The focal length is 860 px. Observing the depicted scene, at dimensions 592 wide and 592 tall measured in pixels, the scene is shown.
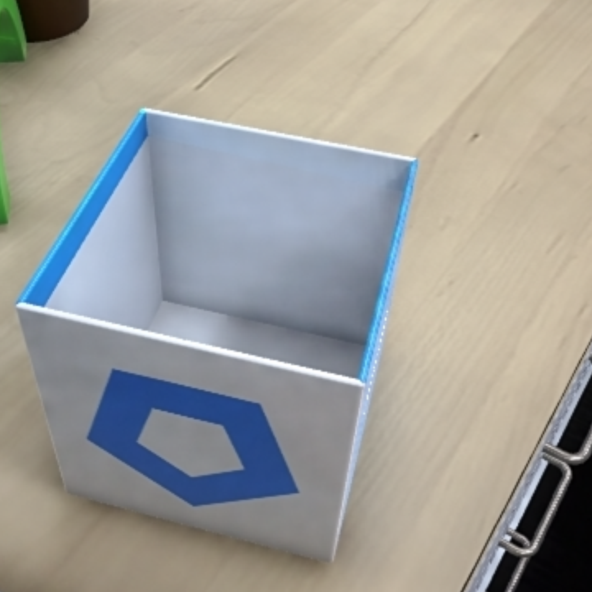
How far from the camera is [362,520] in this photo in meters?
0.281

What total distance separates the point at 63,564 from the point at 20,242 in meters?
0.149

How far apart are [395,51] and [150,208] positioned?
233 mm

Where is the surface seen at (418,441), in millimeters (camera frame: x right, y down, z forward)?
(43, 51, 303)

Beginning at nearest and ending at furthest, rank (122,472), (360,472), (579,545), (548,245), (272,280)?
(122,472), (360,472), (272,280), (548,245), (579,545)

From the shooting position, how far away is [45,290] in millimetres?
227

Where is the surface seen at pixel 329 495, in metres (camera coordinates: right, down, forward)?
(0.009, 0.056, 0.242)

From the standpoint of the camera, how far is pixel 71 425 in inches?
9.81

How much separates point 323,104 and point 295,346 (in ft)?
0.538

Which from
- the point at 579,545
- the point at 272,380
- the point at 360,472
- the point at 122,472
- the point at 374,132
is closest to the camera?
the point at 272,380

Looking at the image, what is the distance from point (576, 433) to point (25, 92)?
1149mm

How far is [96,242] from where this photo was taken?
256 mm

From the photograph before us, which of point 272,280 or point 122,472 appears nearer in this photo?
point 122,472

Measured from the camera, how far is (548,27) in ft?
1.655

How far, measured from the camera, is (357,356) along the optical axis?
1.067 ft

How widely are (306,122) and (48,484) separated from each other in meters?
0.226

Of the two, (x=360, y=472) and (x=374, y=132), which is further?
(x=374, y=132)

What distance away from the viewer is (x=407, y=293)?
35.2cm

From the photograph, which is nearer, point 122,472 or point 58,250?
point 58,250

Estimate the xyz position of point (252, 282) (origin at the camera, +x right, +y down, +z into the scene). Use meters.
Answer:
(-0.016, -0.005, 0.319)

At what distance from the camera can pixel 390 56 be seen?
18.68 inches

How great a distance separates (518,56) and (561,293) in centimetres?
18.2

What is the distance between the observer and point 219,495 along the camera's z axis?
0.257 meters
